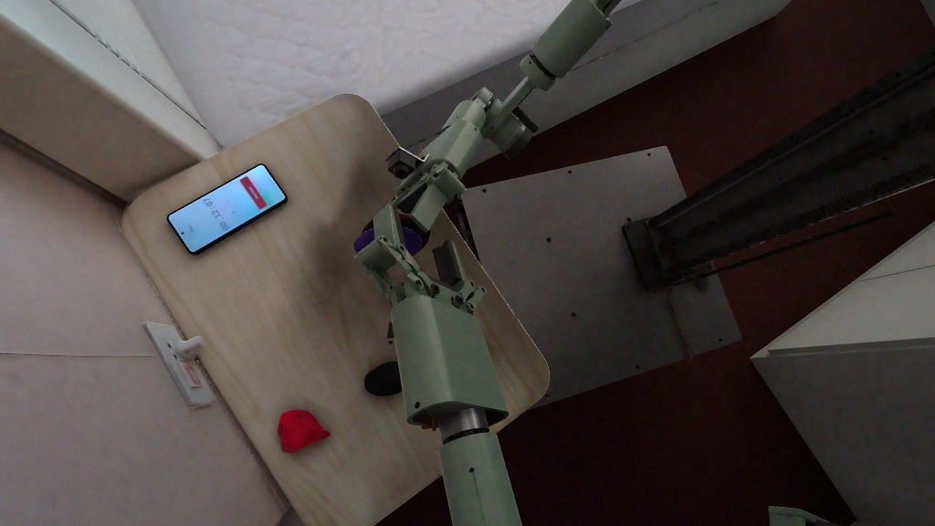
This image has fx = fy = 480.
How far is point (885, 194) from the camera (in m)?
0.64
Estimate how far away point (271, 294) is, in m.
0.72
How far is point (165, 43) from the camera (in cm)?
90.1
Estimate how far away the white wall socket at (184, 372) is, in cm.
62.3
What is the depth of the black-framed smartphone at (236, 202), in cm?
68.2
